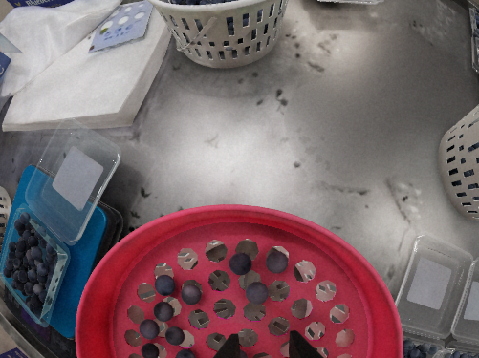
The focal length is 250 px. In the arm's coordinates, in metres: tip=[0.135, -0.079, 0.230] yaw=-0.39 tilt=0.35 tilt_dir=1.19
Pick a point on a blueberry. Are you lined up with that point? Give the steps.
Blueberry: at (260, 292)
Spot straight below the gripper: (259, 276)
Gap right in the picture ~ 0.000 m
Gap up in the picture ~ 0.014 m (measured in the arm's xy plane; from this camera angle, the point appears below the landing spot)
Picture right, in the arm's axes = (cos(yaw), sin(yaw)) = (cos(-0.39), sin(-0.39)) = (0.925, -0.380)
Picture up, in the arm's axes = (-sin(yaw), cos(yaw)) = (0.380, 0.925)
Move = gap right * picture right + gap up * picture up = 0.000 * (0.925, -0.380) + 0.014 * (0.380, 0.925) = (0.005, 0.013) m
New position = tip + move = (0.135, -0.079) + (0.005, 0.013) = (0.140, -0.066) m
Length of the move = sqrt(0.005**2 + 0.013**2) = 0.014 m
Lined up (within 0.02 m)? 0.014 < 0.02, so yes
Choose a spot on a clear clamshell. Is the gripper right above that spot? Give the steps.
Clear clamshell: at (73, 202)
Spot straight below the gripper: (259, 276)
Gap right in the picture ~ -0.211 m
Gap up in the picture ~ 0.086 m
Picture right, in the arm's axes = (cos(yaw), sin(yaw)) = (cos(-0.39), sin(-0.39)) = (0.925, -0.380)
Picture up, in the arm's axes = (-sin(yaw), cos(yaw)) = (0.380, 0.925)
Move = gap right * picture right + gap up * picture up = -0.211 * (0.925, -0.380) + 0.086 * (0.380, 0.925) = (-0.162, 0.160) m
New position = tip + move = (0.135, -0.079) + (-0.162, 0.160) = (-0.027, 0.081) m
Length of the move = sqrt((-0.162)**2 + 0.160**2) = 0.228 m
Lined up (within 0.02 m)? 0.228 >= 0.02, so no
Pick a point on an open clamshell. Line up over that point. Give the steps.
Open clamshell: at (446, 282)
Spot straight below the gripper: (259, 276)
Gap right in the picture ~ 0.256 m
Gap up in the picture ~ -0.038 m
Picture right, in the arm's axes = (cos(yaw), sin(yaw)) = (cos(-0.39), sin(-0.39)) = (0.925, -0.380)
Picture up, in the arm's axes = (-sin(yaw), cos(yaw)) = (0.380, 0.925)
Move = gap right * picture right + gap up * picture up = 0.256 * (0.925, -0.380) + (-0.038) * (0.380, 0.925) = (0.222, -0.132) m
New position = tip + move = (0.135, -0.079) + (0.222, -0.132) = (0.357, -0.211) m
Length of the move = sqrt(0.222**2 + (-0.132)**2) = 0.258 m
Lined up already (within 0.02 m)? 0.258 >= 0.02, so no
